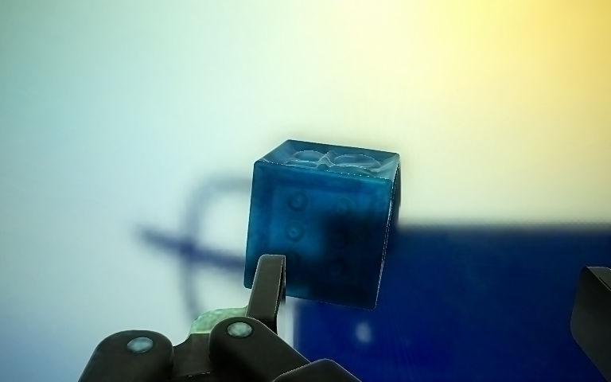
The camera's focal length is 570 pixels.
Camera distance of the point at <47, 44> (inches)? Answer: Roughly 11.2 inches.
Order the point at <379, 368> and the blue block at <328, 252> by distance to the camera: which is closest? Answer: The blue block at <328, 252> is nearer.
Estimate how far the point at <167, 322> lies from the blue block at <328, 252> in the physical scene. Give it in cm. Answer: My estimate is 13.0 centimetres.
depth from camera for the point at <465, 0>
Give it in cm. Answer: Approximately 24.0 centimetres.
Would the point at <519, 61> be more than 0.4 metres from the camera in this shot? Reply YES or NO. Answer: NO
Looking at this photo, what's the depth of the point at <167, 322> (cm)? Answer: 31.3 centimetres from the camera.
